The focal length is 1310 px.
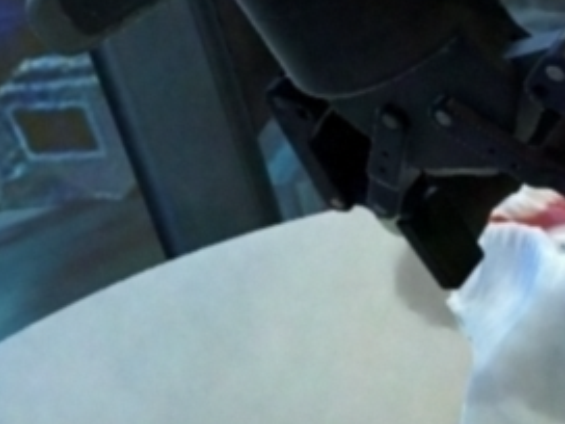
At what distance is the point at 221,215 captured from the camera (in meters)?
1.88

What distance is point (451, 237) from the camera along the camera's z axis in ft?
1.60

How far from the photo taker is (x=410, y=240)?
0.48 m

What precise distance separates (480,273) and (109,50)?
121.5cm

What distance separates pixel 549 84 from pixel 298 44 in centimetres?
7.4

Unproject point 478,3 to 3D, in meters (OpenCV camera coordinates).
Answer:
(0.058, -0.061, 0.382)

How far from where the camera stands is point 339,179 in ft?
1.58

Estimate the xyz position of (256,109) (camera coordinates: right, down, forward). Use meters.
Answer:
(-0.037, -0.146, 1.853)

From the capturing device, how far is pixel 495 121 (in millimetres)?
399

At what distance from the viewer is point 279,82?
46.1cm

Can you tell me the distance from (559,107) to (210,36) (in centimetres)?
139.7

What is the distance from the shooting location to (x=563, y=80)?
365 millimetres

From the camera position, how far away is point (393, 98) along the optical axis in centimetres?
42.2

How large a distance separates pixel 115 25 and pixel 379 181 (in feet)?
0.41

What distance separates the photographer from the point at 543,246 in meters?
0.57

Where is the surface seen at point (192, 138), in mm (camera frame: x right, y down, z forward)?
(-126, -103, 1822)

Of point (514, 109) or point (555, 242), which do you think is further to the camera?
point (555, 242)

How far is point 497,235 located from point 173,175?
4.204 ft

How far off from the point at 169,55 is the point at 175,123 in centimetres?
10.7
